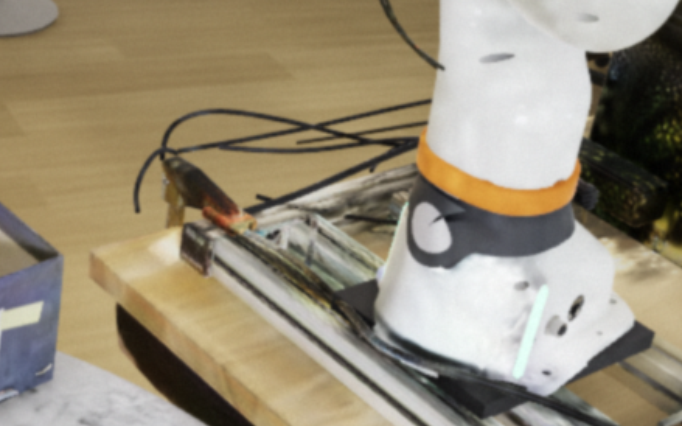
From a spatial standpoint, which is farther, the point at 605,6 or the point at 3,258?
the point at 3,258

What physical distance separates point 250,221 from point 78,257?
1580 millimetres

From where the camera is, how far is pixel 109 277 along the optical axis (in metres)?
1.22

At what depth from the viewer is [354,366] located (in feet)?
3.60

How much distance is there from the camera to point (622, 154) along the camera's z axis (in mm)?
1414

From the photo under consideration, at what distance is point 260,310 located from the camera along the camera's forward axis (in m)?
1.18

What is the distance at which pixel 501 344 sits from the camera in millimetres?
1053

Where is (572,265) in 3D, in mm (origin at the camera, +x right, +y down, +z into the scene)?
(174, 39, 1075)

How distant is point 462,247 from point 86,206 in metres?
2.00

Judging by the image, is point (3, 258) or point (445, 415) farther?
point (3, 258)

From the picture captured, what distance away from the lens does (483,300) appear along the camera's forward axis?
1.04 m

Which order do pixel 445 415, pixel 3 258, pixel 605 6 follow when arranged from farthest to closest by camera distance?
pixel 3 258 > pixel 445 415 > pixel 605 6

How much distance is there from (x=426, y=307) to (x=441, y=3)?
22.4 centimetres

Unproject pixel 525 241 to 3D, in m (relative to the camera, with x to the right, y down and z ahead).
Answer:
(0.133, 0.021, 1.024)

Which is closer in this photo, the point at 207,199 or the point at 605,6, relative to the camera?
the point at 605,6

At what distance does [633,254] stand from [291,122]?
1.184ft

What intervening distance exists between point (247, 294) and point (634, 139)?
1.456ft

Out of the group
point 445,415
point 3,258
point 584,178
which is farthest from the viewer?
point 584,178

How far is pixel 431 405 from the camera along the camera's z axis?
104.6 centimetres

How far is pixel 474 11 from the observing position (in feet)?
3.27

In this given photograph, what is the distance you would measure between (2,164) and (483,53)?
219.7 cm

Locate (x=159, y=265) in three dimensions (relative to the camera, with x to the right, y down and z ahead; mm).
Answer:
(-158, 45, 1228)

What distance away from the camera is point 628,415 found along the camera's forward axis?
1153 millimetres
